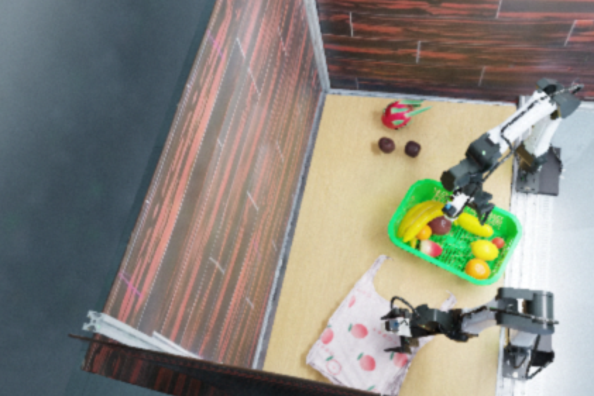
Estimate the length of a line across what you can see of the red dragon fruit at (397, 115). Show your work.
Physical size ≈ 14.6 cm
Opposite edges: (385, 125), (417, 100)
Size in the image = √((417 - 385)² + (125 - 100)²) = 41 px
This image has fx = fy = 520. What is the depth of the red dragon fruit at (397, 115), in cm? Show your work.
Distance from the camera = focal length × physical size / size in the image = 520 × 14.6 / 41 = 185.2 cm
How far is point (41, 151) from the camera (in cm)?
219.0
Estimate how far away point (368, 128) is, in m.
1.96
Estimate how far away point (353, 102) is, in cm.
202.3
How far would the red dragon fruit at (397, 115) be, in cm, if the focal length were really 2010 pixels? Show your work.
Distance from the camera = focal length × physical size / size in the image = 2010 × 14.6 / 41 = 715.8 cm
